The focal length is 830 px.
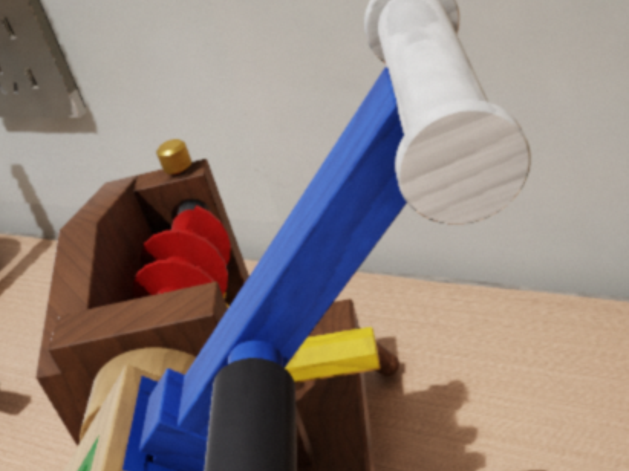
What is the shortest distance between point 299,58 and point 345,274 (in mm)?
304

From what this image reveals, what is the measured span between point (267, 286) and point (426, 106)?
0.139 feet

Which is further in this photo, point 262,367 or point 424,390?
point 424,390

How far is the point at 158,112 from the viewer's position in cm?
48.1

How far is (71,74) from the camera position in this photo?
0.495 m

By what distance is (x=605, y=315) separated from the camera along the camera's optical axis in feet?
1.324

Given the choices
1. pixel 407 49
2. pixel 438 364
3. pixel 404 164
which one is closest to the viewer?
pixel 404 164

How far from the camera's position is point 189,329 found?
17.4 centimetres

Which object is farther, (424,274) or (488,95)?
(424,274)

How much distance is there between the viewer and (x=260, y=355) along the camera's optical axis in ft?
0.423

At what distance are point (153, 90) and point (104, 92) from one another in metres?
0.038

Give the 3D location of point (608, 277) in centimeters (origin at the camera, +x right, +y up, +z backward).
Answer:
(14.3, -2.1, -40.8)

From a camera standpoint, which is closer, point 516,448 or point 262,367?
point 262,367

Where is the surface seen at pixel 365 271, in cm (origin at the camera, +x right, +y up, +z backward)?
(2.9, -2.1, -48.0)

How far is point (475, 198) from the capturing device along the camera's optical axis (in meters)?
0.097

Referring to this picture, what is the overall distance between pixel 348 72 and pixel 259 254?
15.1 cm

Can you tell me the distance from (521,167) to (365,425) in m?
0.245

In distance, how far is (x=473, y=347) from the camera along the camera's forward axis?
1.334 feet

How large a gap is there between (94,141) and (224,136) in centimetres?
10.4

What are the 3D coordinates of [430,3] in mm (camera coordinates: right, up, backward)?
(17, 35, -127)

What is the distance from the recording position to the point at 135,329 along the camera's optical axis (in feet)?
0.572

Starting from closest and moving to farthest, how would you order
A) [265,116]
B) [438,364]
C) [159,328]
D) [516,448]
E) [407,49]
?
[407,49] < [159,328] < [516,448] < [438,364] < [265,116]

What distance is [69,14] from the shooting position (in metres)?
0.467
